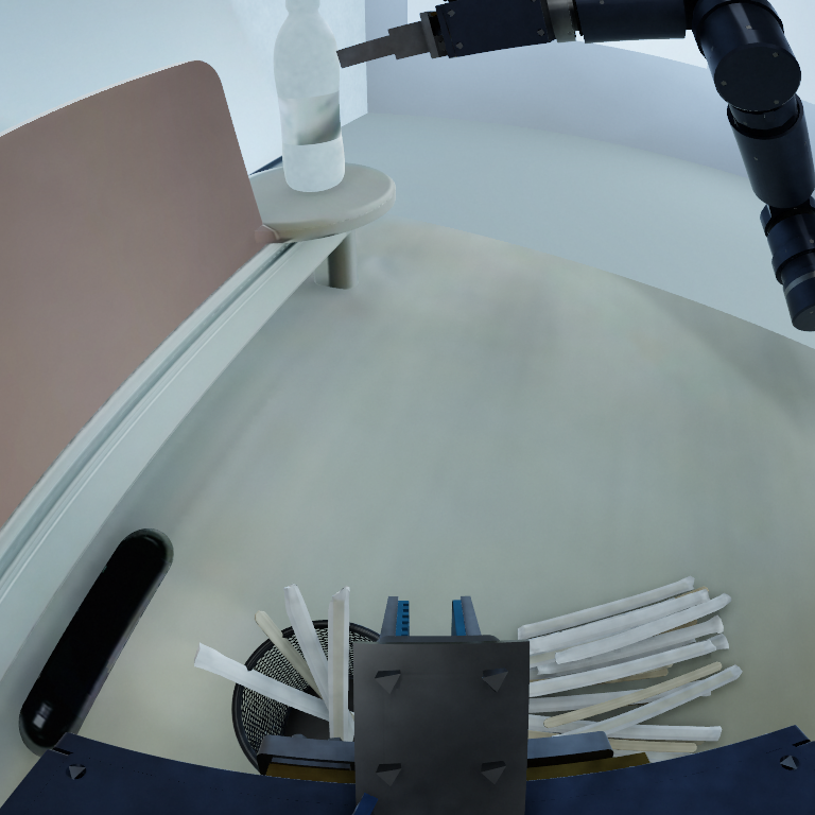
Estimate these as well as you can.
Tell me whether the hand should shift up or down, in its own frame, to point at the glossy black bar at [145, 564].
down
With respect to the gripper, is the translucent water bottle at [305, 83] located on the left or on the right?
left
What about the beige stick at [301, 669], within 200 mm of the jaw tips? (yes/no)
yes
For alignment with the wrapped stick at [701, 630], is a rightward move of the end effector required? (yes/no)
yes
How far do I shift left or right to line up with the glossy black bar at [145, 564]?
left: 22.0 cm
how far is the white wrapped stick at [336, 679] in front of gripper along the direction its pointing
5.0 cm
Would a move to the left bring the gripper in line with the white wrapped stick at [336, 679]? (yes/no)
yes
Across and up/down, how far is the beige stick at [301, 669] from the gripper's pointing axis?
left: 6.4 cm, down: 6.7 cm
